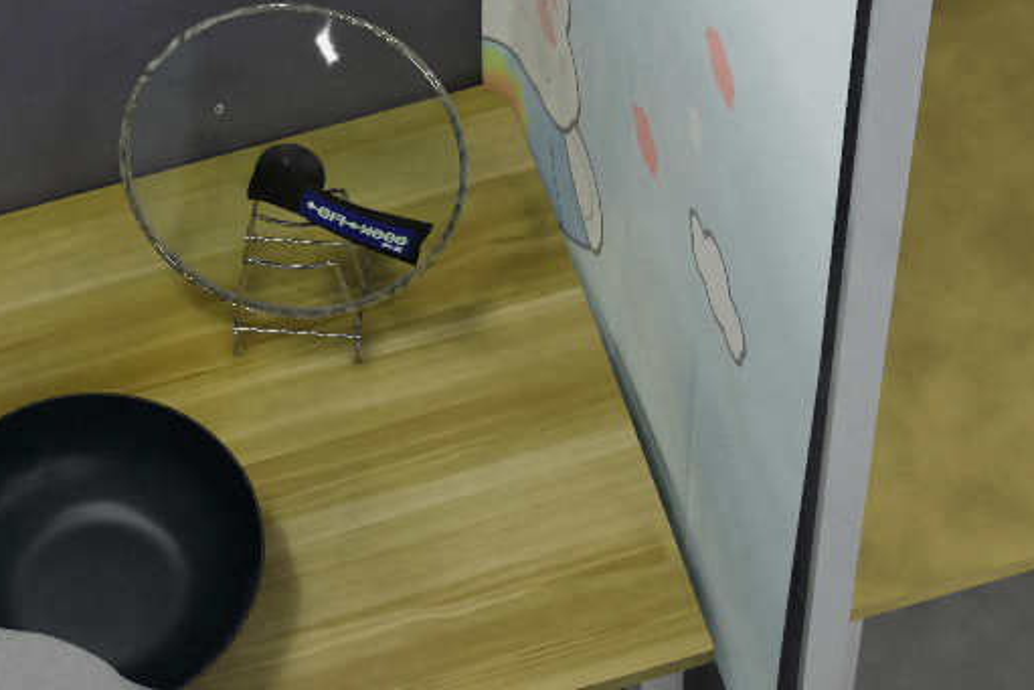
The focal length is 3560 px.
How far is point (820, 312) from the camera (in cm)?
237.7
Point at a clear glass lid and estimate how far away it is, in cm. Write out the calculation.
Pixel: (251, 83)
Edges: (119, 149), (467, 161)
Span in pixels = sqrt((467 - 119)^2 + (161 - 149)^2) = 348 px
Real span: about 30.3 cm
Depth = focal length * real span / span in pixels = 3560 * 30.3 / 348 = 310.0 cm
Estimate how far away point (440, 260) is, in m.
3.231
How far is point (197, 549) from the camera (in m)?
3.075
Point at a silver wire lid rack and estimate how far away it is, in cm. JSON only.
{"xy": [357, 342], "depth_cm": 315.6}
